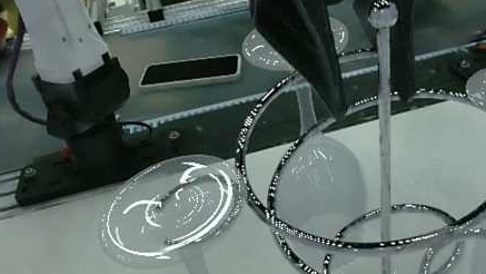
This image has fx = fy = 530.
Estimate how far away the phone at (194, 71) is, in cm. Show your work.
Actual span ≈ 16.3 cm
Endpoints: (141, 78), (241, 66)
Span in the image = sqrt((241 - 141)^2 + (78 - 66)^2) = 101 px
Distance = focal length * actual span / span in the image = 530 * 16.3 / 101 = 85.5 cm
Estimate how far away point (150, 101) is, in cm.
80.8
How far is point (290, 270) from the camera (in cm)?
50.5
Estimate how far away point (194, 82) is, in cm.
83.5
